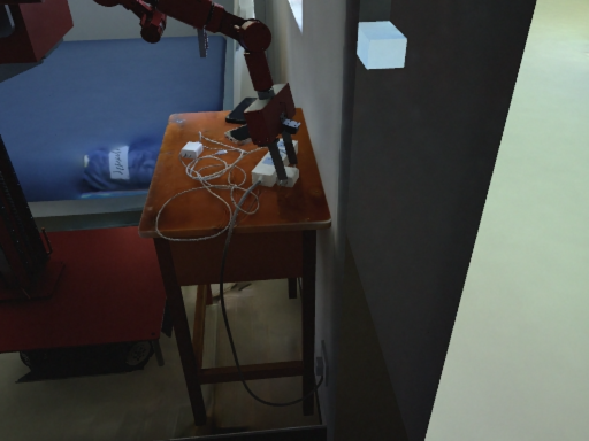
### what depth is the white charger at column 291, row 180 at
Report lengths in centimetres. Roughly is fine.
113 centimeters, roughly.

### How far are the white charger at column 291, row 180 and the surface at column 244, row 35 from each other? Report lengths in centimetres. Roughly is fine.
roughly 34 centimeters

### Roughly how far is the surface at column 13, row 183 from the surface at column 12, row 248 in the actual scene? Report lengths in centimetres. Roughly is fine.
It comes to 19 centimeters.

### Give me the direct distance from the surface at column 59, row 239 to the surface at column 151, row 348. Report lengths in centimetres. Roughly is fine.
Looks like 54 centimeters.

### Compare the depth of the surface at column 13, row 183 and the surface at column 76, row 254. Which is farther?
The surface at column 76, row 254 is the farther one.

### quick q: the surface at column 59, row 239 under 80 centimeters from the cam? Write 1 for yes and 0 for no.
0

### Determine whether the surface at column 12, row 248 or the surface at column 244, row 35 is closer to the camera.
The surface at column 244, row 35 is the nearer one.

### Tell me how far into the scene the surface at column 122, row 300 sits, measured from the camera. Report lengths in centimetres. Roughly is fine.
154 centimeters or so.

